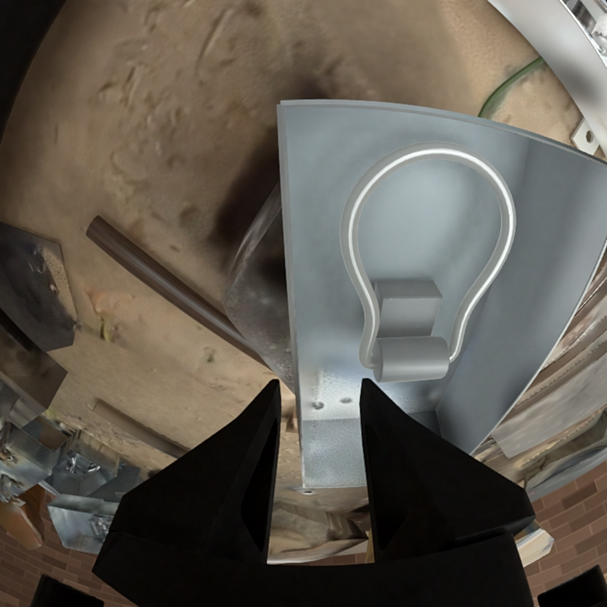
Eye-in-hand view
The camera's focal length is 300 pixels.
Of the dark scrap sheet @ (50, 315) and the spot at pixel (531, 346), the one in front from the camera's view is the spot at pixel (531, 346).
Between the spot at pixel (152, 274) and the spot at pixel (234, 473), the one closer to the camera is the spot at pixel (234, 473).
The Euclidean distance from the spot at pixel (531, 346) to the dark scrap sheet @ (50, 315) measures 37.2cm.
In the depth comparison of the spot at pixel (375, 167) and the spot at pixel (337, 194), the closer one is the spot at pixel (375, 167).
